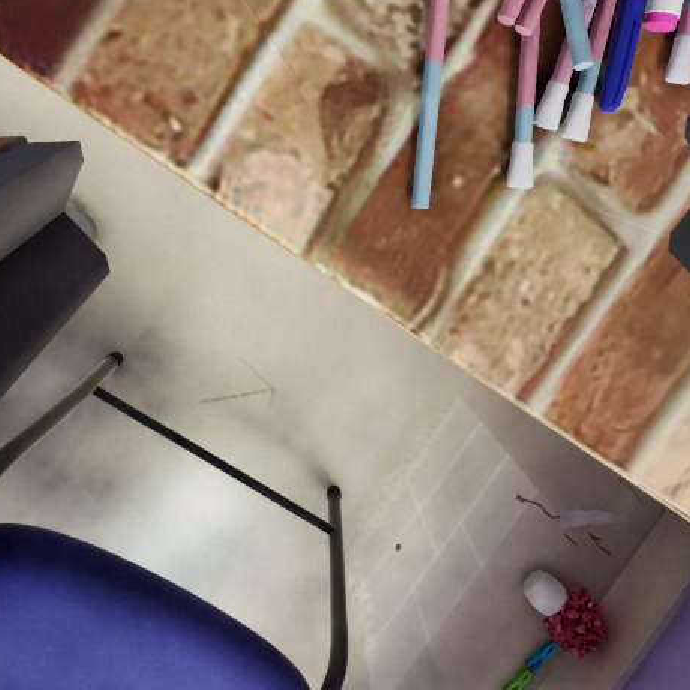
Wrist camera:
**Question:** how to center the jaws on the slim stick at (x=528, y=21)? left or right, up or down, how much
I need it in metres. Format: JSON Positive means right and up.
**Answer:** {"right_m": 0.056, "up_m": 0.009}

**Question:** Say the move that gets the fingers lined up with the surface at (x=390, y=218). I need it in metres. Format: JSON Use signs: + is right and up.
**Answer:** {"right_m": 0.003, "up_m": -0.065}

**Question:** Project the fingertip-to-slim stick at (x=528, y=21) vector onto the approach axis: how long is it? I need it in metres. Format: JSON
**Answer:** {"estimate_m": 0.182}

